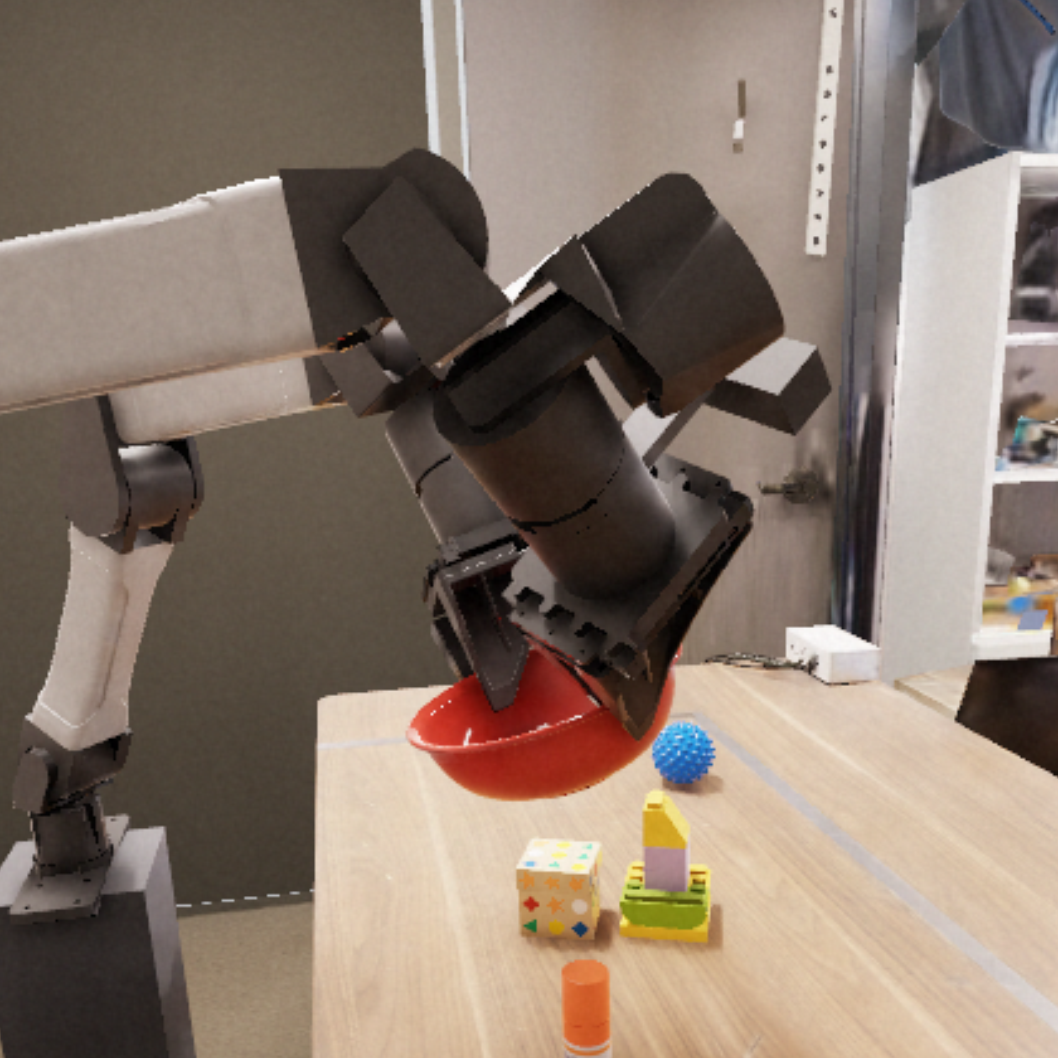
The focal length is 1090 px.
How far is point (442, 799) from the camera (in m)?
1.10
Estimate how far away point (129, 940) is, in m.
0.95
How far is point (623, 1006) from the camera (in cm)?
73.4
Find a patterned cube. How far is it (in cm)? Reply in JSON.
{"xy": [555, 900], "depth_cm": 81.6}
